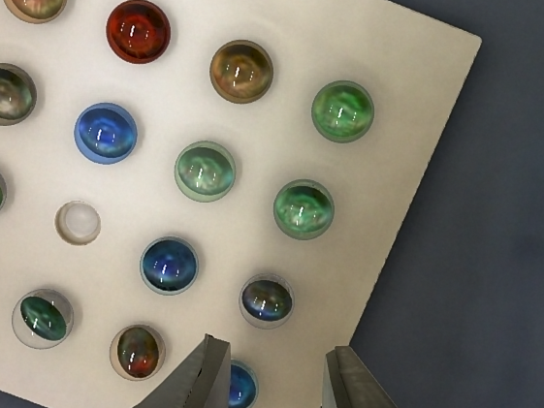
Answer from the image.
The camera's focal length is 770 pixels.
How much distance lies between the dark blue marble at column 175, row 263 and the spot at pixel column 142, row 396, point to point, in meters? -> 0.042 meters
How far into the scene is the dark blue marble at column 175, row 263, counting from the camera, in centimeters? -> 17.6 centimeters
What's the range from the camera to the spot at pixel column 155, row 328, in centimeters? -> 19.1 centimeters
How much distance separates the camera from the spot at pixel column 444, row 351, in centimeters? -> 19.8 centimeters
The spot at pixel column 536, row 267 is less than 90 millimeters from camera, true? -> No
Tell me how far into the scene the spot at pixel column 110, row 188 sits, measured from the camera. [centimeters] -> 18.3 centimeters
